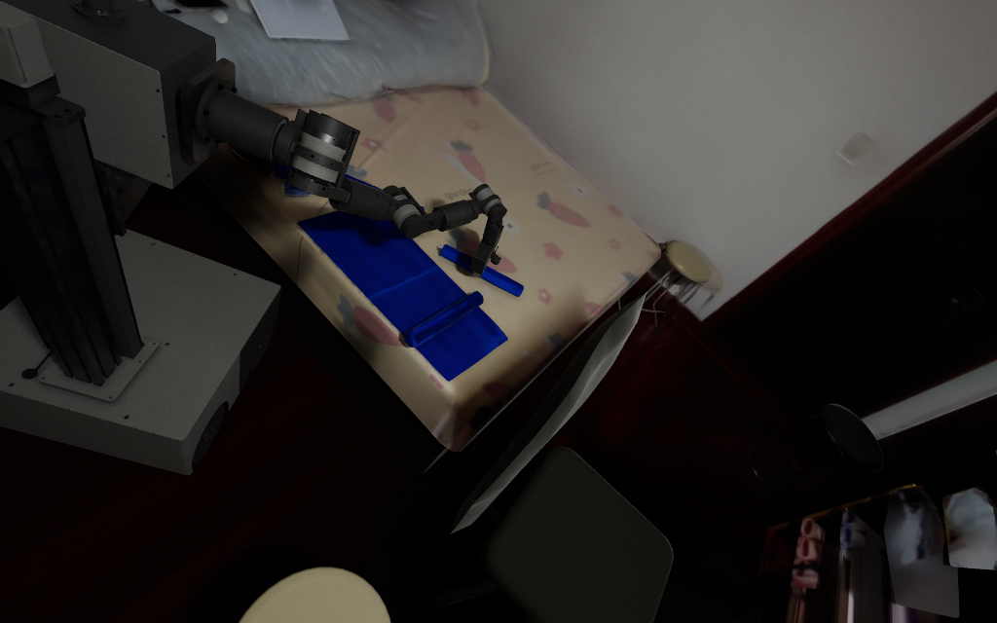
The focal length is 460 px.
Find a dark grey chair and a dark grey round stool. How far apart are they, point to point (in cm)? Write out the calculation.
Dark grey chair: pixel (597, 546), depth: about 126.6 cm
Dark grey round stool: pixel (851, 446), depth: about 208.8 cm
Difference across the image: about 133.9 cm
Depth difference = 208.8 - 126.6 = 82.2 cm
Distance = sqrt(difference across the image^2 + depth difference^2) = sqrt(133.9^2 + 82.2^2) = 157.1 cm
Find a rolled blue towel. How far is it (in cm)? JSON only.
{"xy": [437, 322], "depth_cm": 135.4}
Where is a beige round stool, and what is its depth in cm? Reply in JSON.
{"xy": [689, 269], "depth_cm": 243.9}
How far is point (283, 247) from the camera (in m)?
1.51
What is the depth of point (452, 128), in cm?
214.8
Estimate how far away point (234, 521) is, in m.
1.36
